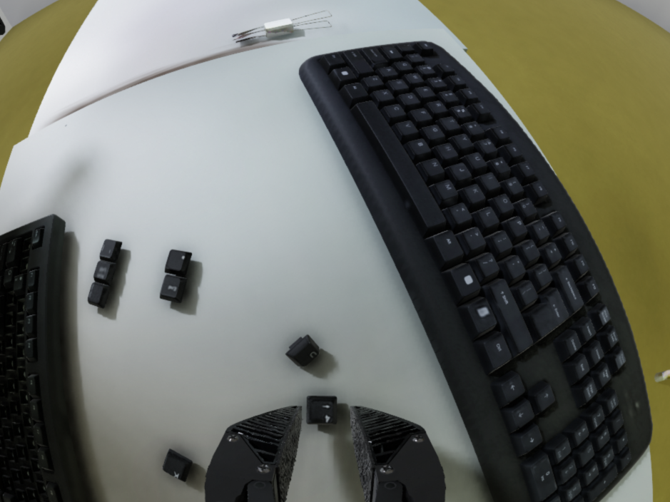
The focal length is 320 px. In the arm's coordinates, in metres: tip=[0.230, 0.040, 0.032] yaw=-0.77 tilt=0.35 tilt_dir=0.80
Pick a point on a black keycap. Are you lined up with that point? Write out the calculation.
Black keycap: pixel (315, 413)
Going straight down, the gripper lands at: (326, 411)
Error right in the picture ≈ -0.007 m
Error up in the picture ≈ -0.001 m
Picture right, in the arm's axes = (cos(yaw), sin(yaw)) = (cos(-0.77), sin(-0.77)) = (0.718, -0.696)
Picture up, in the arm's axes = (-sin(yaw), cos(yaw)) = (0.696, 0.718)
Move = error right × picture right + error up × picture up = -0.007 × (0.718, -0.696) + (-0.001) × (0.696, 0.718) = (-0.006, 0.004) m
New position = tip + move = (0.230, 0.040) + (-0.006, 0.004) = (0.224, 0.044) m
Distance to move = √((-0.006)² + 0.004²) = 0.007 m
Lined up (within 0.02 m)? 0.007 < 0.02, so yes
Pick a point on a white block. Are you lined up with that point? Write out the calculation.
White block: pixel (280, 30)
Going straight down, the gripper lands at: (326, 411)
Error right in the picture ≈ -0.062 m
Error up in the picture ≈ 0.411 m
Picture right, in the arm's axes = (cos(yaw), sin(yaw)) = (cos(-0.77), sin(-0.77)) = (0.718, -0.696)
Picture up, in the arm's axes = (-sin(yaw), cos(yaw)) = (0.696, 0.718)
Move = error right × picture right + error up × picture up = -0.062 × (0.718, -0.696) + 0.411 × (0.696, 0.718) = (0.242, 0.338) m
New position = tip + move = (0.230, 0.040) + (0.242, 0.338) = (0.472, 0.378) m
Distance to move = √(0.242² + 0.338²) = 0.416 m
Lined up (within 0.02 m)? 0.416 ≥ 0.02, so no
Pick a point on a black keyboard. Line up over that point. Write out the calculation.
Black keyboard: pixel (483, 237)
Going straight down, the gripper lands at: (326, 411)
Error right in the picture ≈ 0.104 m
Error up in the picture ≈ 0.104 m
Picture right, in the arm's axes = (cos(yaw), sin(yaw)) = (cos(-0.77), sin(-0.77)) = (0.718, -0.696)
Picture up, in the arm's axes = (-sin(yaw), cos(yaw)) = (0.696, 0.718)
Move = error right × picture right + error up × picture up = 0.104 × (0.718, -0.696) + 0.104 × (0.696, 0.718) = (0.147, 0.002) m
New position = tip + move = (0.230, 0.040) + (0.147, 0.002) = (0.377, 0.042) m
Distance to move = √(0.147² + 0.002²) = 0.147 m
Already lined up (within 0.02 m)? 0.147 ≥ 0.02, so no
